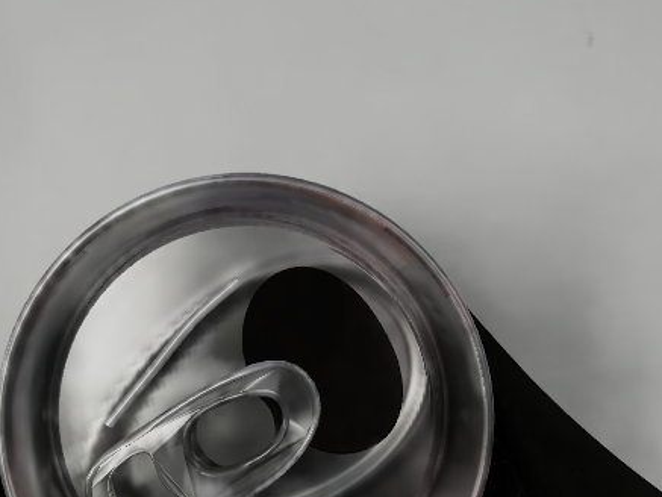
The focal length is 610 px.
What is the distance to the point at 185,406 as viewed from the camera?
2.53 inches

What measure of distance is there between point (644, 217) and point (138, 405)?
0.218 meters

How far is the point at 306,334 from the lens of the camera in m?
0.201

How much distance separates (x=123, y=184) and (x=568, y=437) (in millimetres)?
182

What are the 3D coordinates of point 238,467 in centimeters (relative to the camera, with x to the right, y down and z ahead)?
(-1.0, 2.4, 6.6)

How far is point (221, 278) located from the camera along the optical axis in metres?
0.068

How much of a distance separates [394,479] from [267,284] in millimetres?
134

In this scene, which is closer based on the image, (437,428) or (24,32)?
(437,428)

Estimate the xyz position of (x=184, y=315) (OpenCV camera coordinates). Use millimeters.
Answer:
(-17, 8, 68)

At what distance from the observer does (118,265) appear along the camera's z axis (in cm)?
6.9

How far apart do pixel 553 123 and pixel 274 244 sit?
19.0 centimetres

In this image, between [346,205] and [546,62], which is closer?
[346,205]

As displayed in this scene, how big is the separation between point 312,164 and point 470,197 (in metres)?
0.059

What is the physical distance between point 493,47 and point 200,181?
0.192m

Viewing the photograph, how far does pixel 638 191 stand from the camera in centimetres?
23.5

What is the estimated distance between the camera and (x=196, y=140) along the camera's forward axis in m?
0.221

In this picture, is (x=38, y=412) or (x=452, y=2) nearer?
(x=38, y=412)

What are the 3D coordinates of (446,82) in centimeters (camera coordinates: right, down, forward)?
(4.2, -6.0, 22.9)

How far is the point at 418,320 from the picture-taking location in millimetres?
73

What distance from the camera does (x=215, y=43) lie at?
222mm

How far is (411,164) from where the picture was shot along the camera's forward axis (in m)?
0.227
